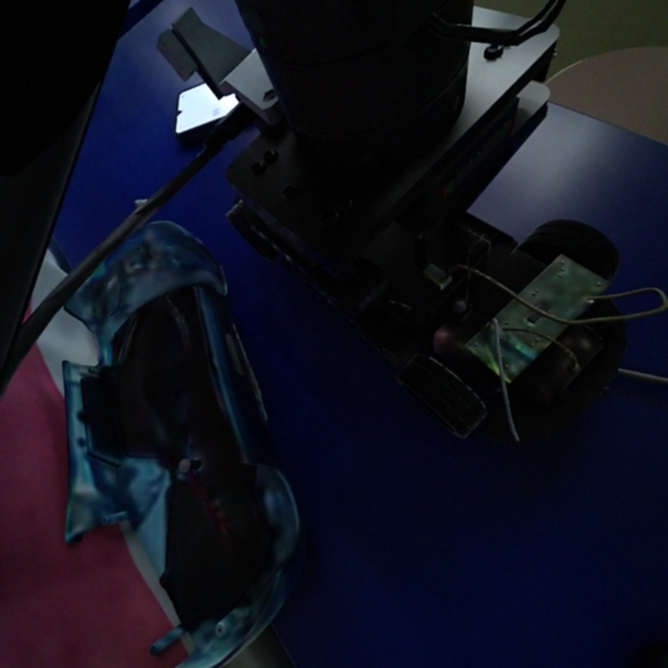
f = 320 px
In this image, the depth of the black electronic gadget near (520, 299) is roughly 123mm.
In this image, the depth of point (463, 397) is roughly 138mm.
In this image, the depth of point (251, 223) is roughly 136mm.
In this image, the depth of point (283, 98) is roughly 89mm.
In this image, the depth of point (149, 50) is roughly 469mm.
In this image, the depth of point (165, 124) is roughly 394mm.
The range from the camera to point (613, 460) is 174mm.
